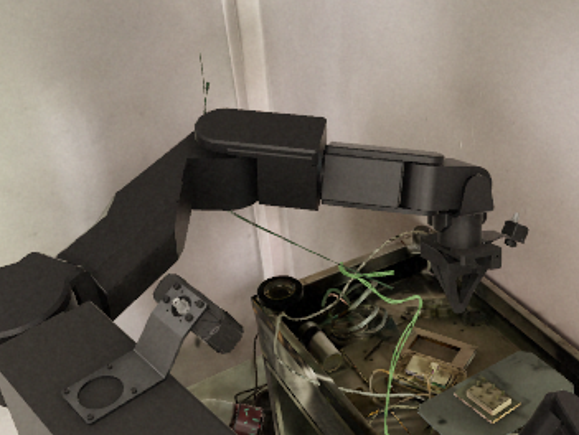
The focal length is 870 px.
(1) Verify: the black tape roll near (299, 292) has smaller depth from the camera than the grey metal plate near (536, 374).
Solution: Nope.
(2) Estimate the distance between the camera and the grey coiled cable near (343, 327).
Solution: Approximately 1.44 metres.
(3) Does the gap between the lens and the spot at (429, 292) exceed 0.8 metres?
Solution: Yep.
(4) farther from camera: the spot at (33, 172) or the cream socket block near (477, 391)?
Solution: The spot at (33, 172).
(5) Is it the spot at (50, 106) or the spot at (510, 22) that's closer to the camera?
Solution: The spot at (510, 22).
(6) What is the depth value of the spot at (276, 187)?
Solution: Approximately 1.11 metres.
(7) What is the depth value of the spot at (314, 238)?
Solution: Approximately 2.09 metres.
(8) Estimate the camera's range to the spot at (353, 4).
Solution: Approximately 1.53 metres.
